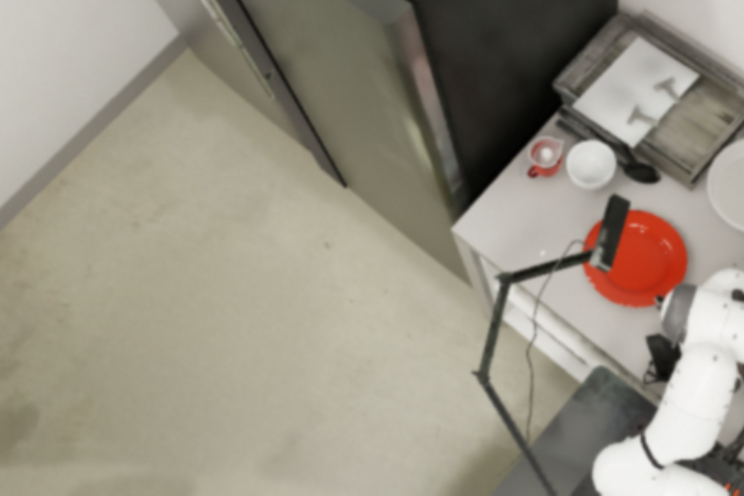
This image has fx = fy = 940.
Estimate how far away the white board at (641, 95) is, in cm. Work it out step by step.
Real size ≈ 20.3 cm
Edge pixels: (609, 66), (662, 115)
Apparent size = √((662 − 609)² + (115 − 66)²) = 72 px
Distance = focal length × real size ÷ apparent size = 940 × 20.3 ÷ 72 = 265.0 cm
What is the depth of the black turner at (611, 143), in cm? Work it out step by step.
Real size ≈ 26.7 cm
Edge pixels: (562, 109), (639, 163)
Apparent size = √((639 − 562)² + (163 − 109)²) = 94 px
Distance = focal length × real size ÷ apparent size = 940 × 26.7 ÷ 94 = 267.0 cm
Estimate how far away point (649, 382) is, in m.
2.27
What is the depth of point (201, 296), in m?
3.59
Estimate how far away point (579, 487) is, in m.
2.11
